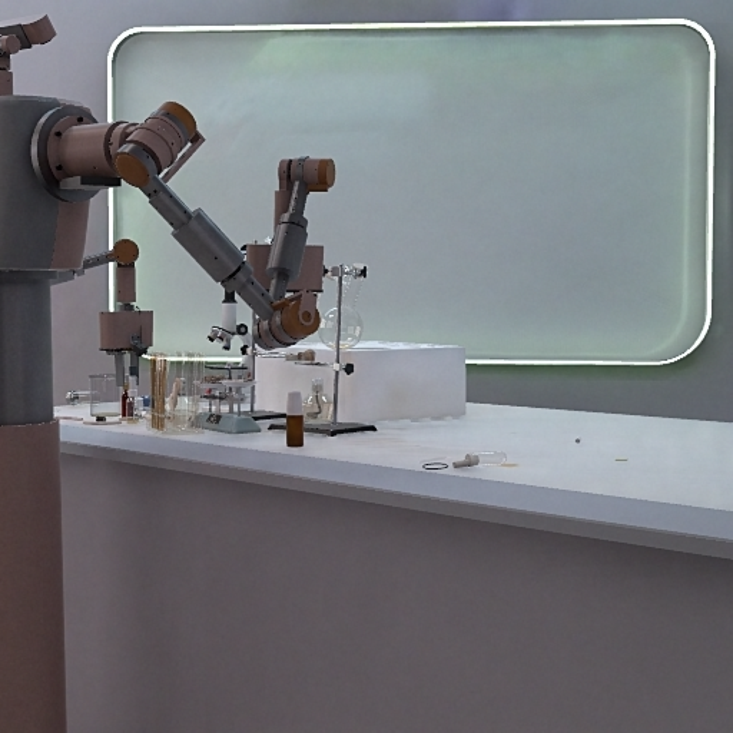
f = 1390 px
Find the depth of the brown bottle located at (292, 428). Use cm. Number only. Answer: 256
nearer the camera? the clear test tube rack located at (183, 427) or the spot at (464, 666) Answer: spot at (464, 666)
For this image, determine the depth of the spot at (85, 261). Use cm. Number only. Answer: 309
